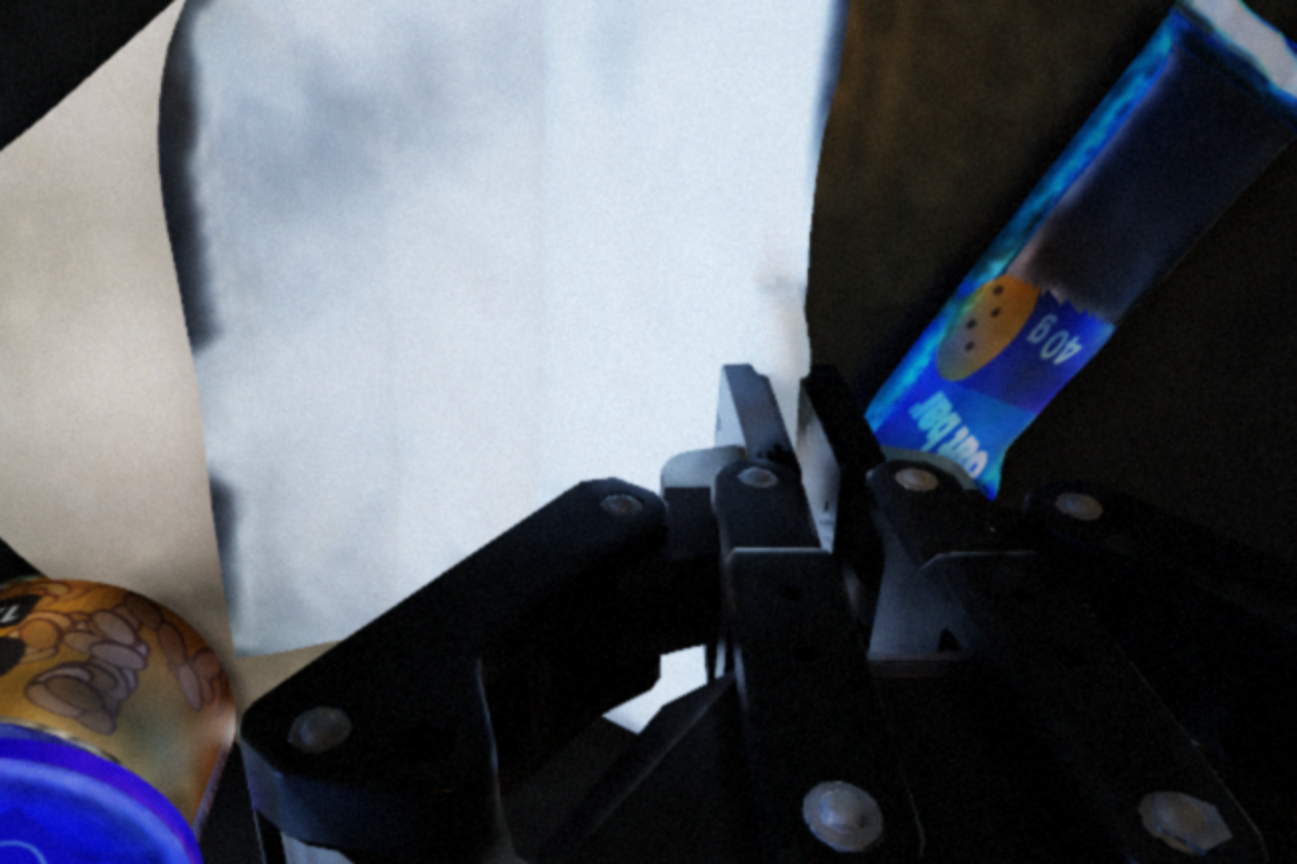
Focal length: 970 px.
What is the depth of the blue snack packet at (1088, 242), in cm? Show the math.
True size ~ 4.1 cm
Endpoints: (1027, 196), (1151, 291)
Size in pixels = sqrt((1151 - 1027)**2 + (291 - 196)**2) = 156 px
Distance = focal length * true size / size in pixels = 970 * 4.1 / 156 = 25.5 cm
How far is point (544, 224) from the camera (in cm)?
22.3
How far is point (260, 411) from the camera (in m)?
0.237
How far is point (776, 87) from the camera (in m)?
0.165
